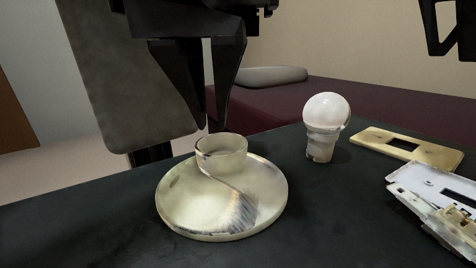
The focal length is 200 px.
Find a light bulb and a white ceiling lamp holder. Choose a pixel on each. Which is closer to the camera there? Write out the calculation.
Light bulb: at (323, 112), depth ~ 23.6 cm
White ceiling lamp holder: at (217, 192), depth ~ 17.9 cm
Compare the depths: 17.9 < 23.6
Closer to the camera: white ceiling lamp holder
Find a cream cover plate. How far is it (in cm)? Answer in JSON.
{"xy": [438, 160], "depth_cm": 25.8}
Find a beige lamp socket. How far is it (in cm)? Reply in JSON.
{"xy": [325, 144], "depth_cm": 25.5}
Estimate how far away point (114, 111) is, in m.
0.293
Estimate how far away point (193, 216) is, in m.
0.170
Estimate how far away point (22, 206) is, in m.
0.207
